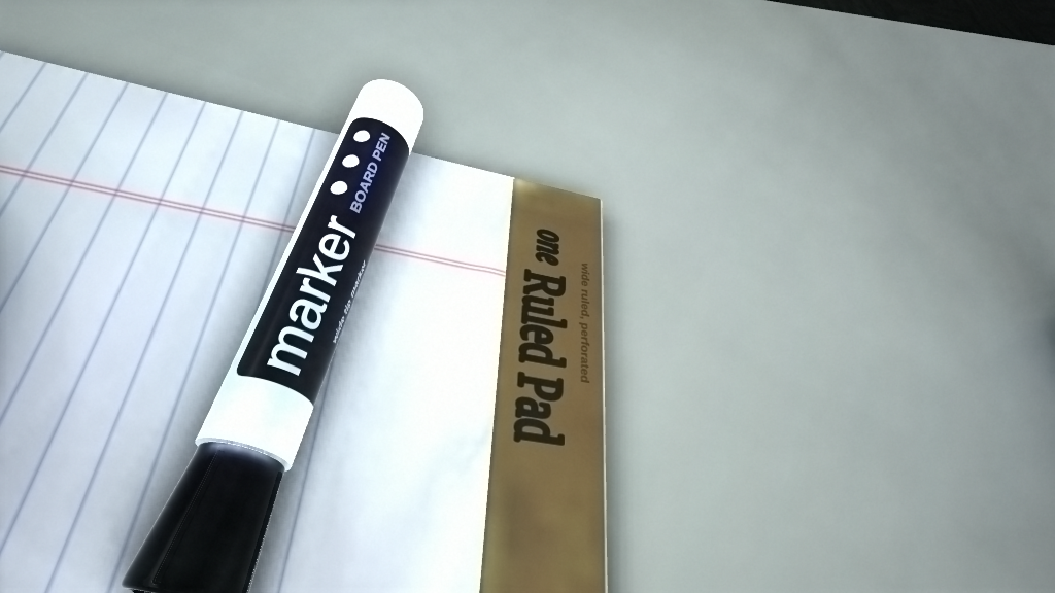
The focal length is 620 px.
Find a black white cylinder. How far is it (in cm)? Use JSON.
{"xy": [360, 160], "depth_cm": 13.7}
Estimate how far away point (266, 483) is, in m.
0.103
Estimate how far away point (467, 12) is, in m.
0.208
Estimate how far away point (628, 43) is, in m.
0.227
